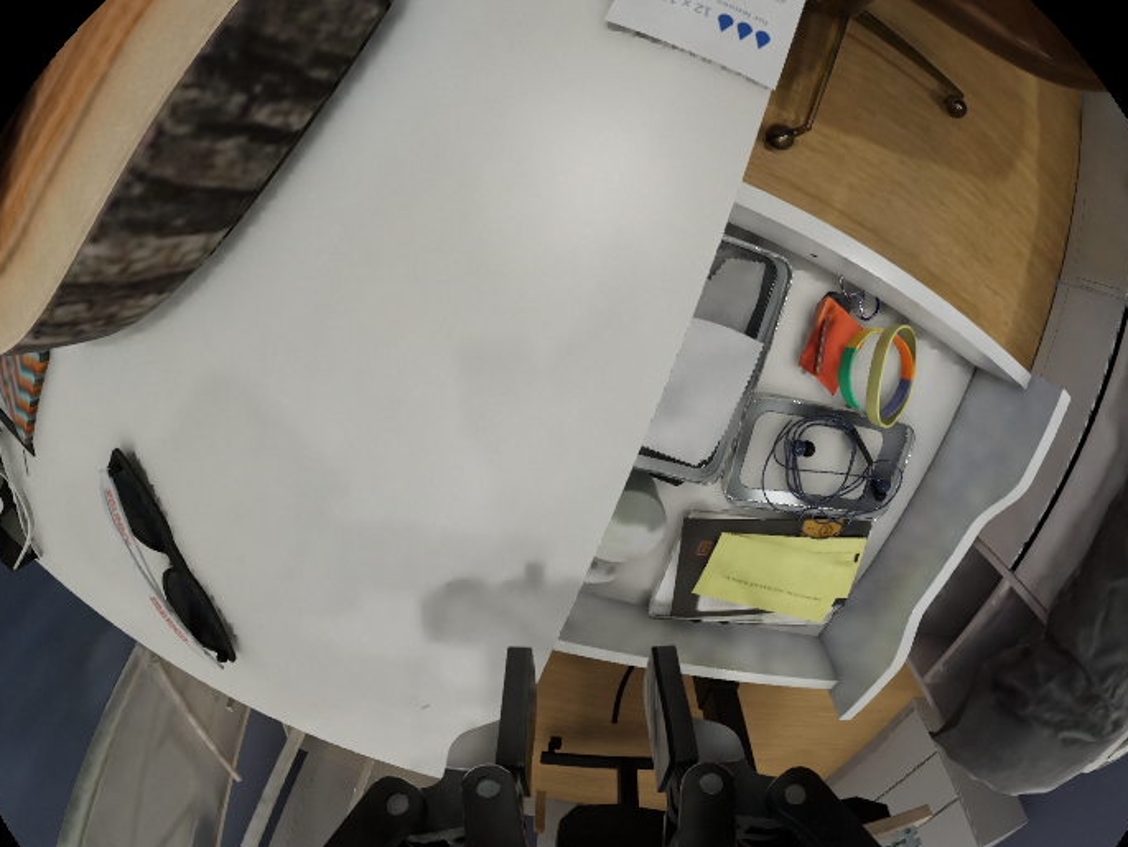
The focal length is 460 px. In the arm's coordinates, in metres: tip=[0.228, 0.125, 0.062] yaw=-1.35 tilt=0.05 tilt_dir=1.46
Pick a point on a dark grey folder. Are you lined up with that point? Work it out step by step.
Dark grey folder: pixel (694, 534)
Going straight down, the gripper lands at: (592, 557)
Gap right in the picture ≈ 0.077 m
Gap up in the picture ≈ -0.082 m (as if seen from straight overhead; perspective puts the point's pixel above the landing spot)
Picture right, in the arm's axes = (cos(yaw), sin(yaw)) = (cos(-1.35), sin(-1.35)) = (0.219, -0.976)
Picture up, in the arm's axes = (-sin(yaw), cos(yaw)) = (0.976, 0.219)
Move = gap right * picture right + gap up * picture up = 0.077 * (0.219, -0.976) + (-0.082) * (0.976, 0.219) = (-0.063, -0.093) m
Goal = tip + move = (0.228, 0.125) + (-0.063, -0.093) = (0.165, 0.032) m
Length of the move = sqrt((-0.063)^2 + (-0.093)^2) = 0.112 m
Lined up (within 0.02 m)? 0.112 >= 0.02, so no
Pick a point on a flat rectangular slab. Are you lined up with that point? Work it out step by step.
Flat rectangular slab: pixel (664, 595)
Going straight down, the gripper lands at: (592, 557)
Gap right in the picture ≈ 0.062 m
Gap up in the picture ≈ -0.141 m
Picture right, in the arm's axes = (cos(yaw), sin(yaw)) = (cos(-1.35), sin(-1.35)) = (0.219, -0.976)
Picture up, in the arm's axes = (-sin(yaw), cos(yaw)) = (0.976, 0.219)
Move = gap right * picture right + gap up * picture up = 0.062 * (0.219, -0.976) + (-0.141) * (0.976, 0.219) = (-0.124, -0.091) m
Goal = tip + move = (0.228, 0.125) + (-0.124, -0.091) = (0.104, 0.034) m
Length of the move = sqrt((-0.124)^2 + (-0.091)^2) = 0.154 m
Lined up (within 0.02 m)? 0.154 >= 0.02, so no
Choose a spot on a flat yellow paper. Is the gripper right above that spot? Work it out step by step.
Flat yellow paper: pixel (745, 561)
Going straight down, the gripper lands at: (592, 557)
Gap right in the picture ≈ 0.119 m
Gap up in the picture ≈ -0.100 m
Picture right, in the arm's axes = (cos(yaw), sin(yaw)) = (cos(-1.35), sin(-1.35)) = (0.219, -0.976)
Picture up, in the arm's axes = (-sin(yaw), cos(yaw)) = (0.976, 0.219)
Move = gap right * picture right + gap up * picture up = 0.119 * (0.219, -0.976) + (-0.100) * (0.976, 0.219) = (-0.072, -0.138) m
Goal = tip + move = (0.228, 0.125) + (-0.072, -0.138) = (0.156, -0.013) m
Length of the move = sqrt((-0.072)^2 + (-0.138)^2) = 0.156 m
Lined up (within 0.02 m)? 0.156 >= 0.02, so no
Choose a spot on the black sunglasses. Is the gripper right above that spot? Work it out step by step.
Black sunglasses: pixel (195, 618)
Going straight down, the gripper lands at: (592, 557)
Gap right in the picture ≈ -0.243 m
Gap up in the picture ≈ -0.068 m
Picture right, in the arm's axes = (cos(yaw), sin(yaw)) = (cos(-1.35), sin(-1.35)) = (0.219, -0.976)
Picture up, in the arm's axes = (-sin(yaw), cos(yaw)) = (0.976, 0.219)
Move = gap right * picture right + gap up * picture up = -0.243 * (0.219, -0.976) + (-0.068) * (0.976, 0.219) = (-0.120, 0.222) m
Goal = tip + move = (0.228, 0.125) + (-0.120, 0.222) = (0.108, 0.347) m
Length of the move = sqrt((-0.120)^2 + 0.222^2) = 0.252 m
Lined up (within 0.02 m)? 0.252 >= 0.02, so no
